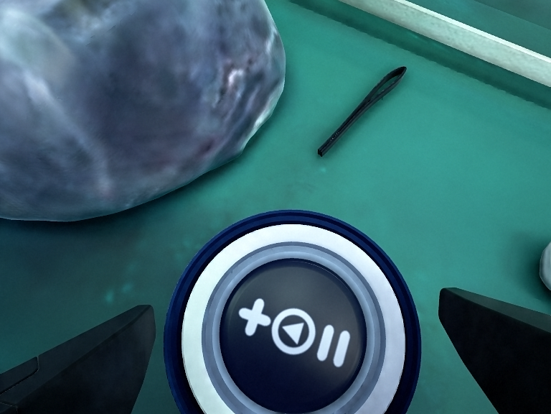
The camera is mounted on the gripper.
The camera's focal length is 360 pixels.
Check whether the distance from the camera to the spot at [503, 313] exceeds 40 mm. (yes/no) Yes
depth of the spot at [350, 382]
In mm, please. Roughly 111 mm
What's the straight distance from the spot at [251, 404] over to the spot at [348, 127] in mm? Roughly 182 mm
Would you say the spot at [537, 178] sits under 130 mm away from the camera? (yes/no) No
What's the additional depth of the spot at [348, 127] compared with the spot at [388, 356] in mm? Roughly 129 mm
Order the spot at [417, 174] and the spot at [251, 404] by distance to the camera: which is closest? The spot at [251, 404]
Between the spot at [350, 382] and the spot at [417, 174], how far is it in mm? Roughly 165 mm
